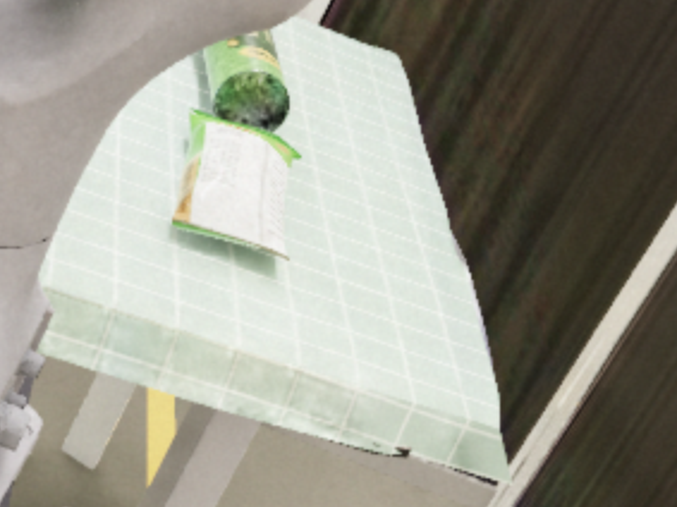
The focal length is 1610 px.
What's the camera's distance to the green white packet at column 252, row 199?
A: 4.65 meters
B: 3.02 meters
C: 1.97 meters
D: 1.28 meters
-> D
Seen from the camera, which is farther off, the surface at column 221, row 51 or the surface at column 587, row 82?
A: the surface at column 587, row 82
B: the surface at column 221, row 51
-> A
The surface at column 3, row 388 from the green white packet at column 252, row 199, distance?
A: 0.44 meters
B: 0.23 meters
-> A
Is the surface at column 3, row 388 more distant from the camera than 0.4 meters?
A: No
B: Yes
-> B
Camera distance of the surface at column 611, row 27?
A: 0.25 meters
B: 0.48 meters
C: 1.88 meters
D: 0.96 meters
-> C
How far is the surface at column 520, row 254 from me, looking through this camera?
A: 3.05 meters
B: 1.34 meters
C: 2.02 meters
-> C
